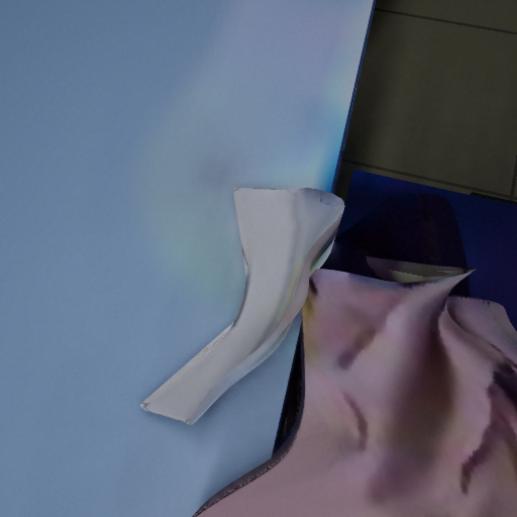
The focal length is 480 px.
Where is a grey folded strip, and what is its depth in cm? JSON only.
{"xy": [270, 302], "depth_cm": 44.1}
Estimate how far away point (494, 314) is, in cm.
52.1
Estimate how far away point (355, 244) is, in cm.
57.5
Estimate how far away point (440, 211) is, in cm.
62.8
